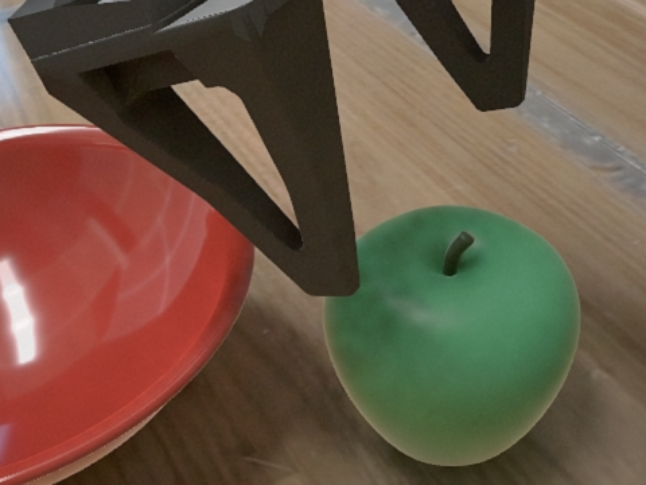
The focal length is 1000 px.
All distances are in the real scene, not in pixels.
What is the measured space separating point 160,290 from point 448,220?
0.102 metres

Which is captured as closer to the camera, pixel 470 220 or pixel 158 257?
pixel 470 220

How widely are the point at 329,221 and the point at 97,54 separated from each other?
5.7 centimetres

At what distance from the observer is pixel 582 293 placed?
13.37 inches

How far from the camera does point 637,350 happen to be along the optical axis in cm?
31.7

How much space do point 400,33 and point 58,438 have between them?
292 mm

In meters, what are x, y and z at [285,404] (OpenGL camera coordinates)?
(-0.012, -0.050, -0.310)

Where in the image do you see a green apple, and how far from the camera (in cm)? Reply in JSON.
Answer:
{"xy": [458, 385], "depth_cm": 24.1}

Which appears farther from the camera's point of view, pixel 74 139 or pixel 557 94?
pixel 557 94

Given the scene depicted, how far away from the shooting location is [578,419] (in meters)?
0.296

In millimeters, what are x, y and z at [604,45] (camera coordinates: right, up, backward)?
(133, 93, -474)

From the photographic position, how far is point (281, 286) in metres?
0.355

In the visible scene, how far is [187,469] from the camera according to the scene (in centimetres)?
29.2

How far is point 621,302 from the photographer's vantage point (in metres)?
0.335

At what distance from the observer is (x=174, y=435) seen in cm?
30.3

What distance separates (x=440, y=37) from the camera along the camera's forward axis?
0.924 feet

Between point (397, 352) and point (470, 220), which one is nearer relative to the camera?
point (397, 352)
